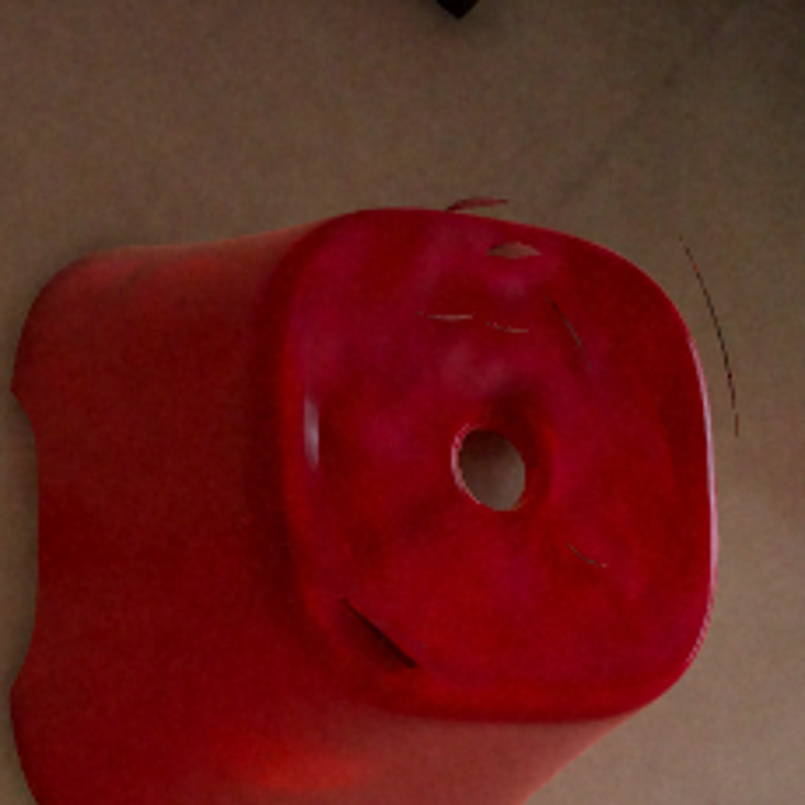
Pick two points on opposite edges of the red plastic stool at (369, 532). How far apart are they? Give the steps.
Actual size ≈ 28.4 cm
Opposite edges: (39, 537), (717, 528)
Apparent size = √((717 - 39)² + (537 - 528)²) = 678 px
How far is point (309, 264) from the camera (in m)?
0.646
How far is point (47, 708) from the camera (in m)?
0.768
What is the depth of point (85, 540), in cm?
74.3
